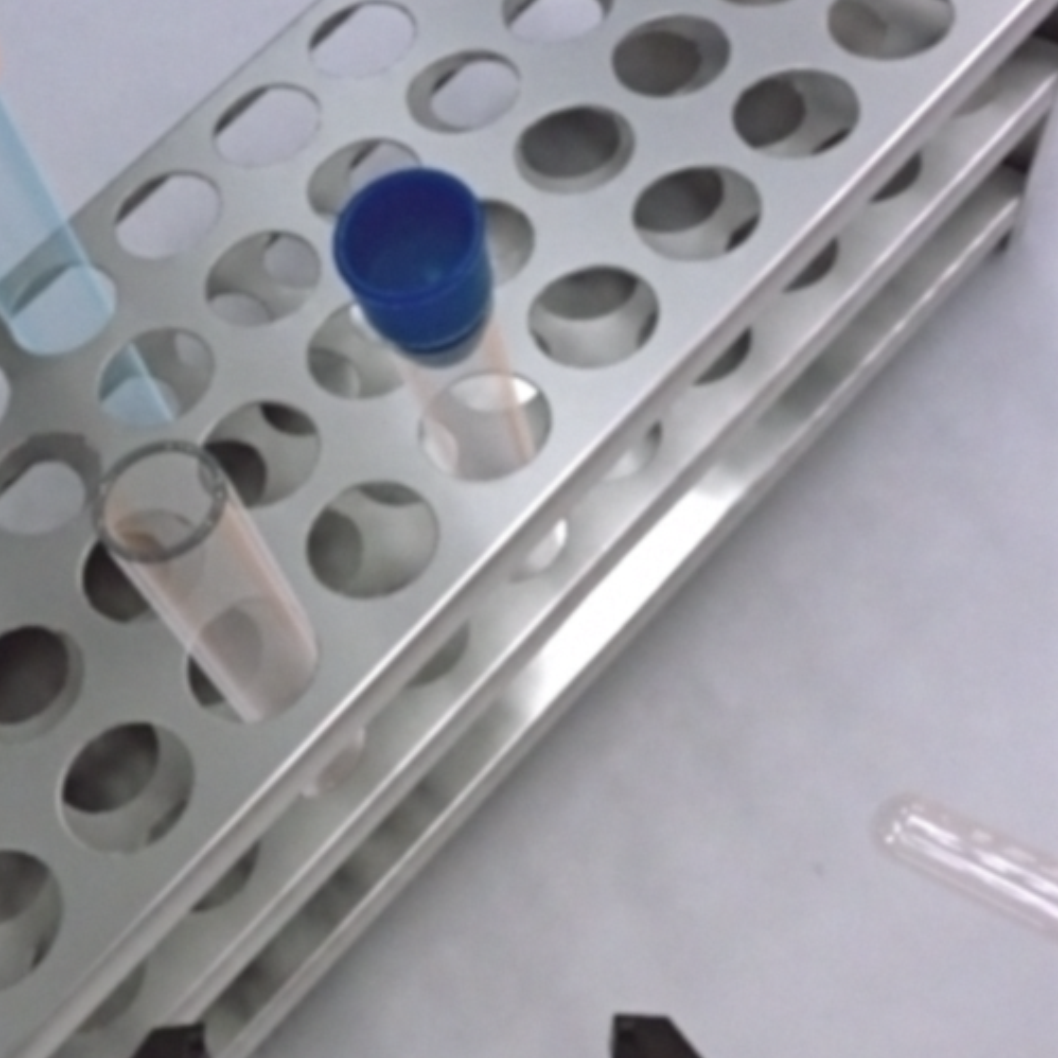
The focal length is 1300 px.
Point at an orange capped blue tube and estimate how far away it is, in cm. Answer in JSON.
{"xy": [13, 230], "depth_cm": 17.8}
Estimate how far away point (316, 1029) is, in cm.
22.5
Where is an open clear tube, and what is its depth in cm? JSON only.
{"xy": [221, 571], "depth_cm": 14.2}
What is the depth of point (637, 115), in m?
0.20
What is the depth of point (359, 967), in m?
0.23
